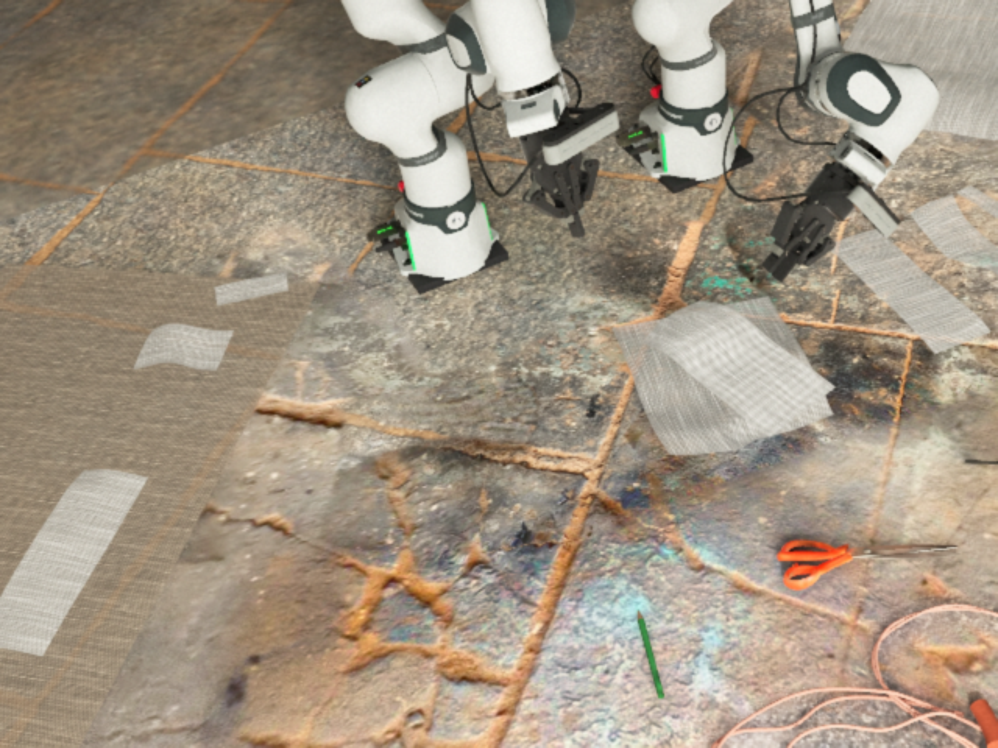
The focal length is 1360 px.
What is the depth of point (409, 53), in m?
2.113
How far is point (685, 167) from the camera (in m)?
2.427
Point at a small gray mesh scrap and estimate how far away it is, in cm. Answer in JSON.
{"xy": [233, 290], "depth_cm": 236.0}
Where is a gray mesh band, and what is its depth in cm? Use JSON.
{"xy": [916, 301], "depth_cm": 213.3}
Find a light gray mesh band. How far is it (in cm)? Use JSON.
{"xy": [58, 582], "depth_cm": 190.6}
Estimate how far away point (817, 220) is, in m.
2.036
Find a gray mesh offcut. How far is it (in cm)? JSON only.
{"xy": [947, 222], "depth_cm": 225.7}
